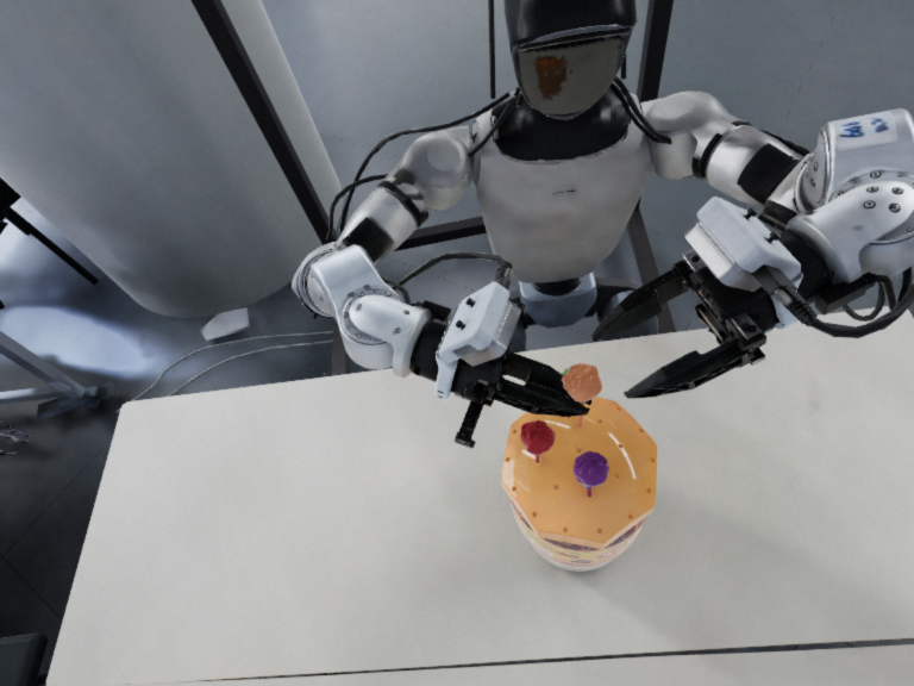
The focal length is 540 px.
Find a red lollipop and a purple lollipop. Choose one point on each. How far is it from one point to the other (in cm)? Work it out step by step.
Red lollipop: pixel (540, 436), depth ≈ 43.9 cm
Purple lollipop: pixel (593, 467), depth ≈ 41.7 cm
Gap in the image plane ≈ 4.2 cm
Depth gap = 43.9 - 41.7 = 2.2 cm
Straight-line distance = sqrt(gap in the image plane^2 + depth gap^2) = sqrt(4.2^2 + 2.2^2) = 4.7 cm
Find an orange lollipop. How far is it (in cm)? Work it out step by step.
Pixel: (576, 380)
Edges: (569, 395), (596, 368)
Size in the image = sqrt((596 - 569)^2 + (395 - 368)^2) = 38 px
Physical size ≈ 2.8 cm
Depth = focal length * physical size / size in the image = 540 * 2.8 / 38 = 39.8 cm
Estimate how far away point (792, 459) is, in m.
0.676
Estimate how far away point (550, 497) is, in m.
0.487
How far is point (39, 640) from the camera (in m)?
0.966
